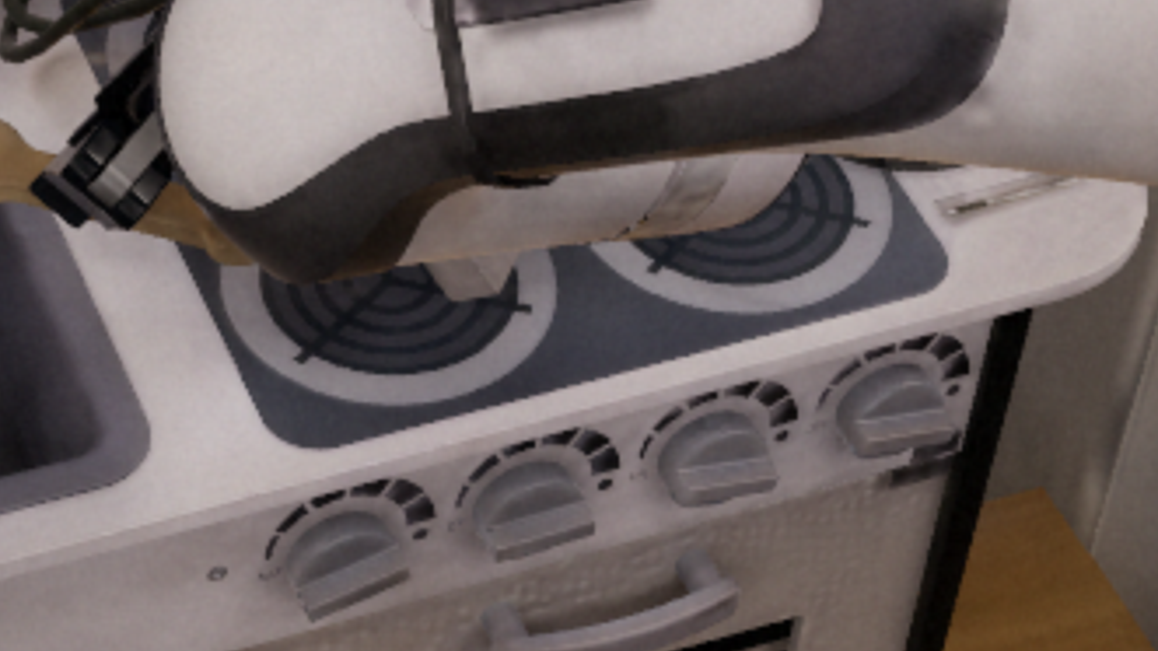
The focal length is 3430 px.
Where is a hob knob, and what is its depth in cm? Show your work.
Position in the image: (512, 498)
Edge pixels: (479, 538), (580, 487)
Size in the image = sqrt((580 - 479)**2 + (538 - 487)**2) = 113 px
Actual size ~ 4.0 cm
Depth = focal length * actual size / size in the image = 3430 * 4.0 / 113 = 121.4 cm
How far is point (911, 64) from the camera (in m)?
0.691
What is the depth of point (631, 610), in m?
1.296
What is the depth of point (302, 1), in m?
0.804
